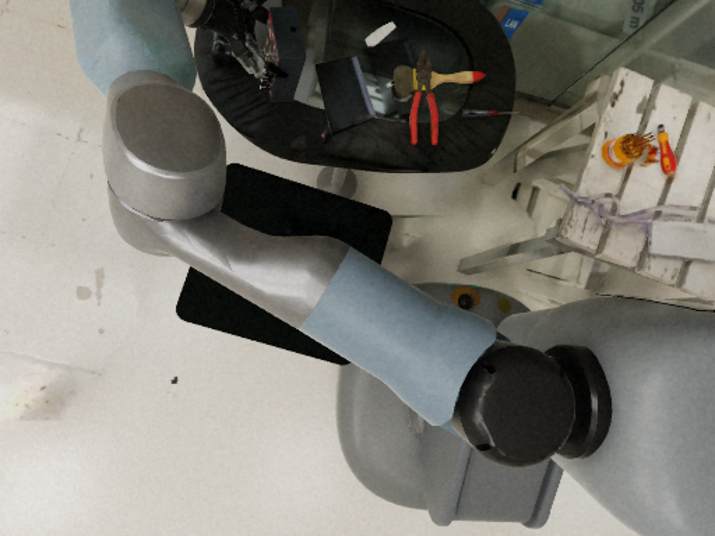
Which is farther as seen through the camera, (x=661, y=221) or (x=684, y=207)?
(x=661, y=221)

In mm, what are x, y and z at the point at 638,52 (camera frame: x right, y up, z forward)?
(691, 530, 1088)

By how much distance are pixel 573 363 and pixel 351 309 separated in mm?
211

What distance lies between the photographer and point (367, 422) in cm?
103.7

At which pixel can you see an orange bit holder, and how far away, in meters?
(633, 151), 0.772 meters

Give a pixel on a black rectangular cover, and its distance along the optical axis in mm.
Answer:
(349, 103), 899 mm

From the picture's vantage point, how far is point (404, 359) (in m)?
0.36

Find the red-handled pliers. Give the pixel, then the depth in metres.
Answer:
(421, 67), 0.909 metres

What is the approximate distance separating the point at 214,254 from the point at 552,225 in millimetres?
681

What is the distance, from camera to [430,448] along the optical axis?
913 mm

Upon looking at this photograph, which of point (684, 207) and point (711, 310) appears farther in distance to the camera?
point (684, 207)

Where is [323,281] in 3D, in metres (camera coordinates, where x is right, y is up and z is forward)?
(-0.027, -0.011, 0.354)

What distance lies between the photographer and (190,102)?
36.3cm

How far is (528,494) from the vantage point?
82.1 centimetres

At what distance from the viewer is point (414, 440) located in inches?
40.92

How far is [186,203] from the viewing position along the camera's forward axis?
0.34 m

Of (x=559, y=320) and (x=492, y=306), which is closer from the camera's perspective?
(x=559, y=320)

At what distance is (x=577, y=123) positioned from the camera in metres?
0.96

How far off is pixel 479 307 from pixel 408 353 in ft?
2.57

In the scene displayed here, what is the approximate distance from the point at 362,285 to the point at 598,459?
0.25 metres
